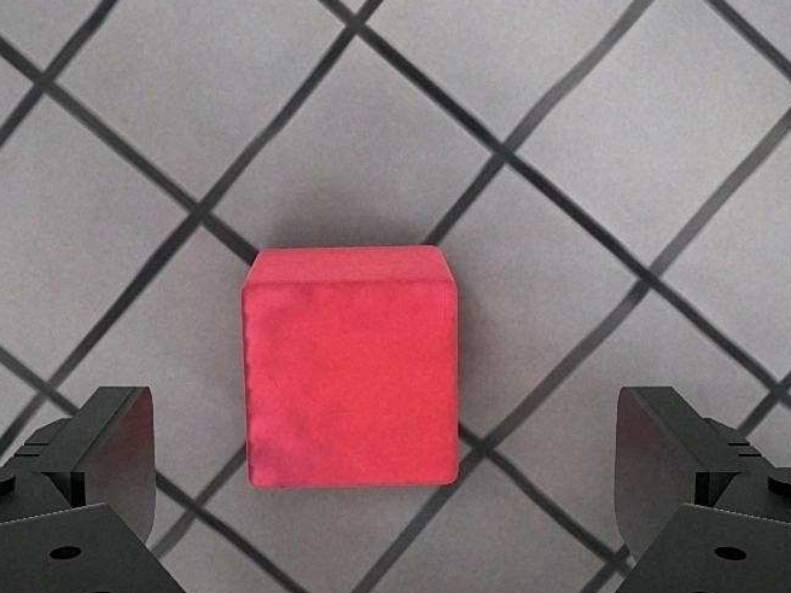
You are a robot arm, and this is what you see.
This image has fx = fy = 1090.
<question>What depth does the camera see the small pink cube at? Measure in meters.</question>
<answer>0.179 meters or so.</answer>
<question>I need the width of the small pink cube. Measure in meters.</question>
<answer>Best guess: 0.035 meters.</answer>
